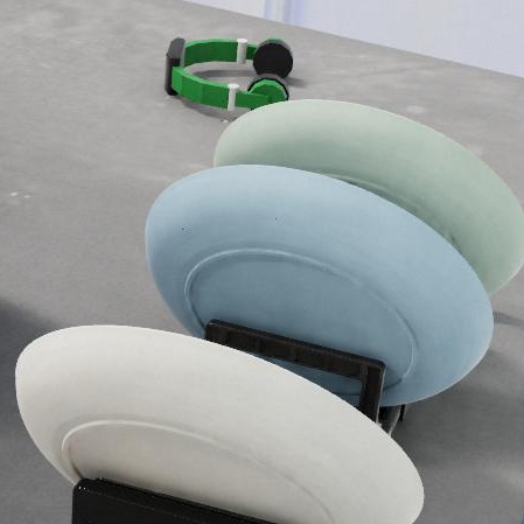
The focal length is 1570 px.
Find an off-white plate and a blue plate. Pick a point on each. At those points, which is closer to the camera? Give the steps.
Off-white plate: pixel (139, 384), depth ≈ 64.6 cm
Blue plate: pixel (250, 226), depth ≈ 78.0 cm
Compare the depths: 64.6 < 78.0
Closer to the camera: off-white plate
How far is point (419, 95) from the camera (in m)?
1.35
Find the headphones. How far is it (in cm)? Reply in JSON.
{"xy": [263, 92], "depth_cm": 125.7}
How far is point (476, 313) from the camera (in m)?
0.81
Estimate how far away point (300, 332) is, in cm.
84.3
